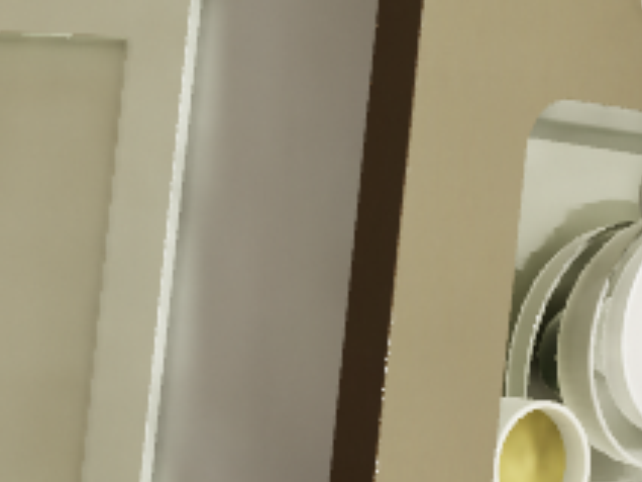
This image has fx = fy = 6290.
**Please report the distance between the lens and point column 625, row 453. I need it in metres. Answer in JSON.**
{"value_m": 4.05}

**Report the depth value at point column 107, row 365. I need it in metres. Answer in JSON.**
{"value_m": 3.92}

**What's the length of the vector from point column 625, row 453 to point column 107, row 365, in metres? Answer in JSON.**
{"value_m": 0.36}

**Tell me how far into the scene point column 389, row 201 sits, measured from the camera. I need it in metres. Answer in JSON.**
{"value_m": 3.74}

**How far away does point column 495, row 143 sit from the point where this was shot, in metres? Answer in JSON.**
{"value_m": 3.79}

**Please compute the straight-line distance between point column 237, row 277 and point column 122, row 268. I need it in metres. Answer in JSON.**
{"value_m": 0.10}

